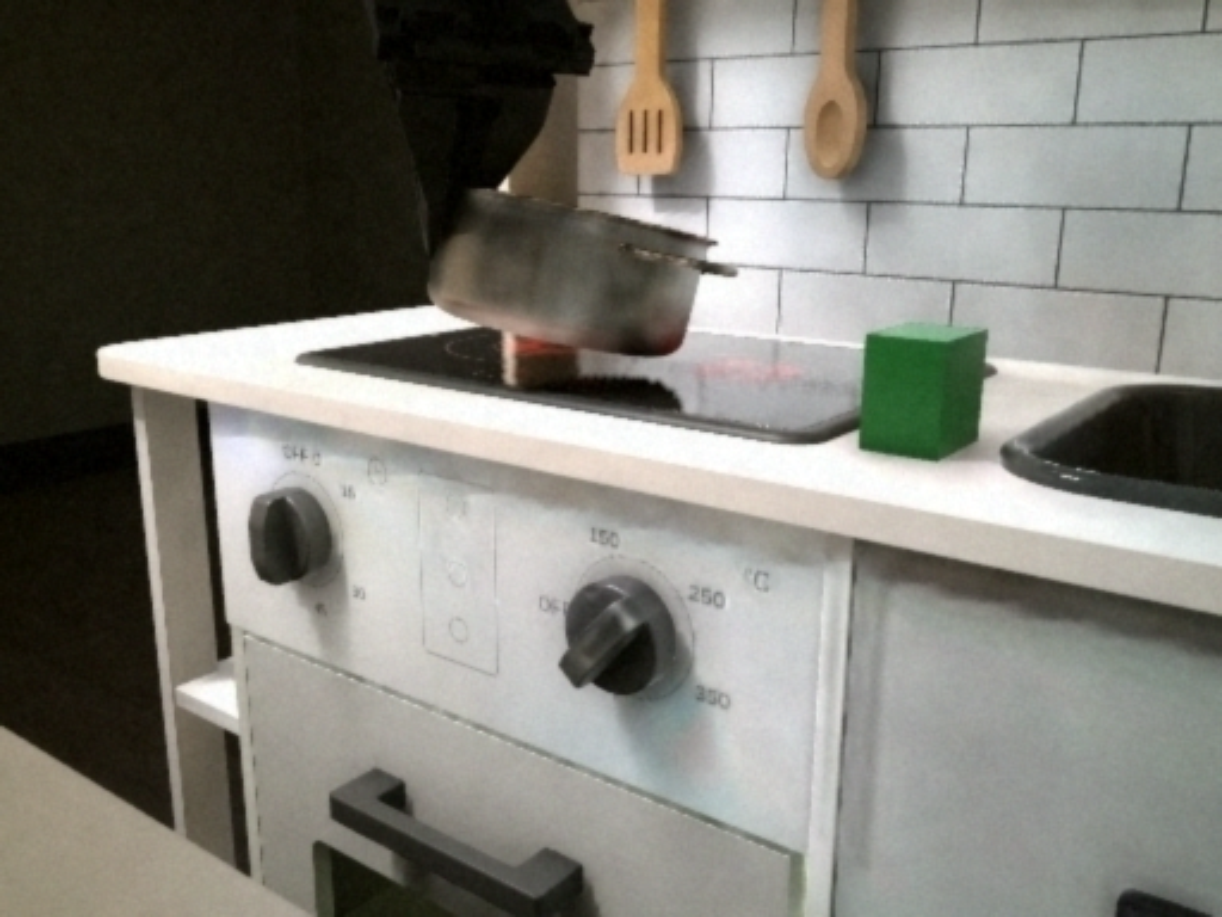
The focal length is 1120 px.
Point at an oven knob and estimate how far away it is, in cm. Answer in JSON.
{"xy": [624, 631], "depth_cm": 36.5}
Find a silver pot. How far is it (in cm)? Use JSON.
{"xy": [571, 282], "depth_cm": 42.5}
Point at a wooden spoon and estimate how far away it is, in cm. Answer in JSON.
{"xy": [836, 137], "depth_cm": 56.9}
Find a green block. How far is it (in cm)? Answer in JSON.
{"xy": [924, 385], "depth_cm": 35.2}
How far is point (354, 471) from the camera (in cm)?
46.9
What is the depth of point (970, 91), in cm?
54.3
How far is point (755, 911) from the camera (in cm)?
38.4
